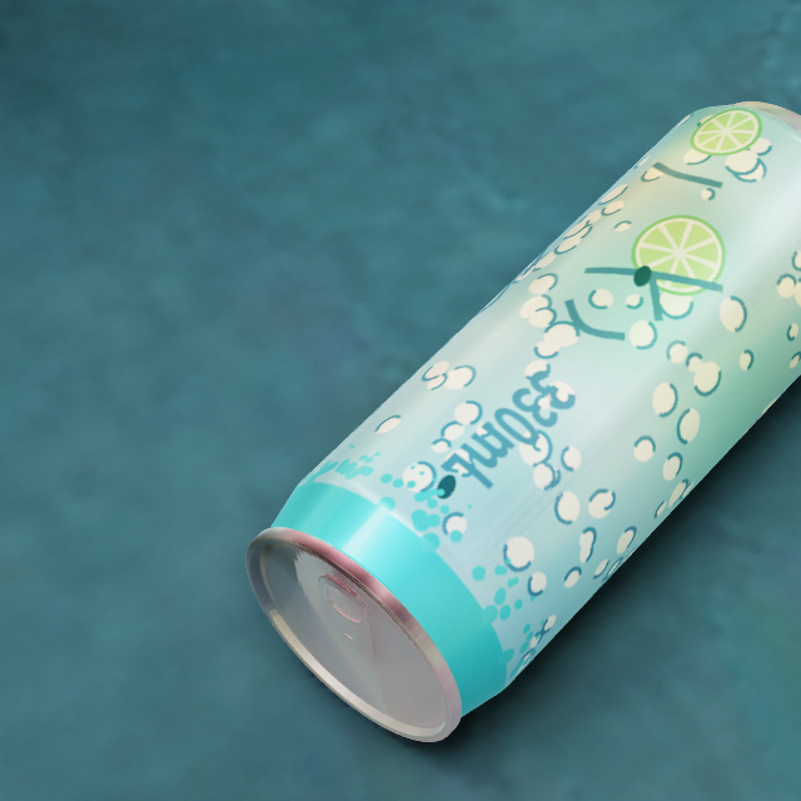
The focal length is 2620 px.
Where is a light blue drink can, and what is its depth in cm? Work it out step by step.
Pixel: (717, 253)
Edges: (479, 312), (675, 507)
Apparent size = √((675 - 479)² + (507 - 312)²) = 276 px
True size ≈ 5.6 cm
Depth = focal length × true size / apparent size = 2620 × 5.6 / 276 = 53.2 cm
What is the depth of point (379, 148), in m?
0.624
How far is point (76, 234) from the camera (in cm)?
60.7
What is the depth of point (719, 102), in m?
0.633
